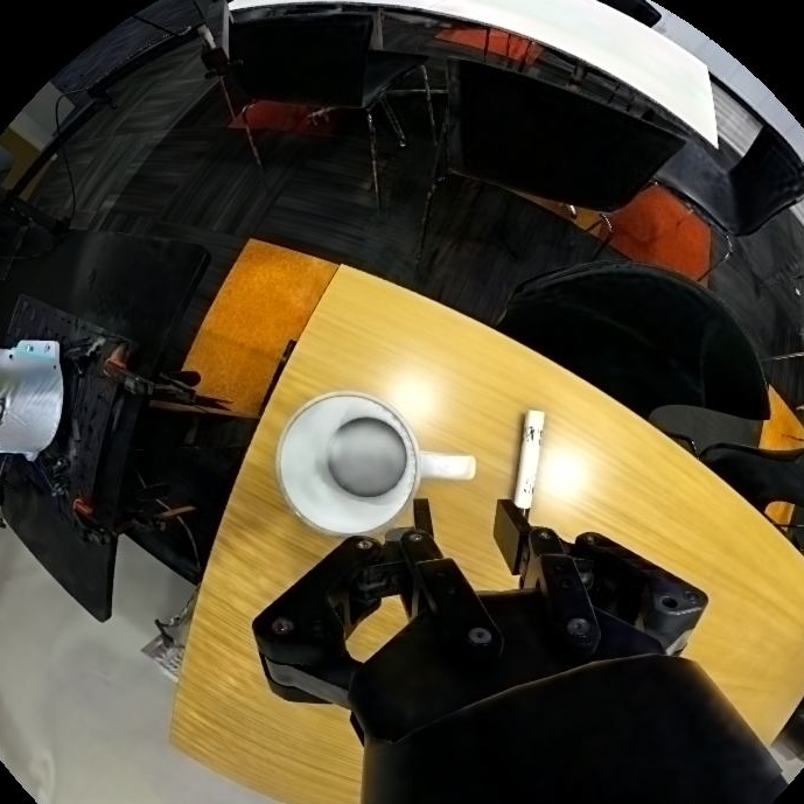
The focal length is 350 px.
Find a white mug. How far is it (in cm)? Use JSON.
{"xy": [322, 477], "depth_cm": 29.4}
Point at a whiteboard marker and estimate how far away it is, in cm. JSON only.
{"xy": [531, 446], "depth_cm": 31.2}
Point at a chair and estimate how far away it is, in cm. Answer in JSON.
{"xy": [521, 153], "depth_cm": 47.9}
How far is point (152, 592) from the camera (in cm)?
85.9
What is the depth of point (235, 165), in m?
1.091
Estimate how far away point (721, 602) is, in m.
0.334
